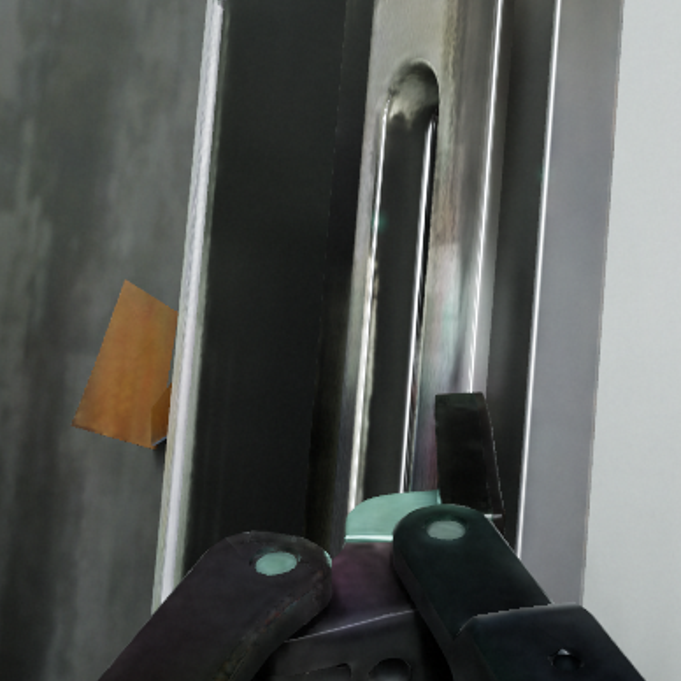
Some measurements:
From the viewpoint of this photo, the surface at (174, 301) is 1.000 metres away.
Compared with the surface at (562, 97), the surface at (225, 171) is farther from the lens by 0.578 metres.
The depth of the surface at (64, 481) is 0.952 metres.
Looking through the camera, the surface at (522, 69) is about 0.224 metres away.
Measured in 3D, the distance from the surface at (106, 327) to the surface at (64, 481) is 0.135 metres.
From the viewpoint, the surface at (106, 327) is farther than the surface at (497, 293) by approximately 0.746 metres.
